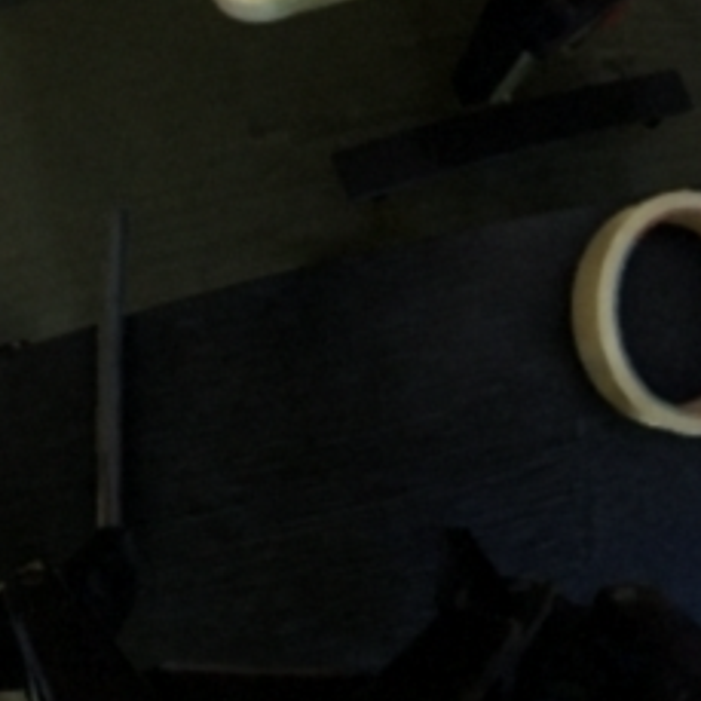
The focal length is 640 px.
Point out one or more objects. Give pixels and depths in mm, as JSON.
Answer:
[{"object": "thin rod", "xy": [111, 224], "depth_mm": 225}]

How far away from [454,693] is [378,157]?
33.78 inches

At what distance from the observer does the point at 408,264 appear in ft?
0.79

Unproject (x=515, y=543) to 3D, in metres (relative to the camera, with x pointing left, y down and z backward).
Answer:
(-0.067, 0.076, -0.242)

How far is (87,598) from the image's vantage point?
0.11 metres

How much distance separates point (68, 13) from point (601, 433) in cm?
110.7

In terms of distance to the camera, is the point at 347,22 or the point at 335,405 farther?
the point at 347,22

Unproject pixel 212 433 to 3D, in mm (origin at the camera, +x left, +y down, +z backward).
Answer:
(52, 31, -236)

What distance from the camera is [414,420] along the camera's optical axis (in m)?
0.24

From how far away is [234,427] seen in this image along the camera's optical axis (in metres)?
0.24

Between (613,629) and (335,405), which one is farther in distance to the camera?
(335,405)

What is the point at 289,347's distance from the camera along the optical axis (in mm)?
238

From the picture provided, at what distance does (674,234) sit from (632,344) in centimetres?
5.2

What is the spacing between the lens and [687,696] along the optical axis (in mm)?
67

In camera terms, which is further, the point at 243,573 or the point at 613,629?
the point at 243,573

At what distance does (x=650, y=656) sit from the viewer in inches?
3.26

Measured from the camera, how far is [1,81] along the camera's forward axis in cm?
93.5

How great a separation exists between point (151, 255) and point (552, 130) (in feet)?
2.08
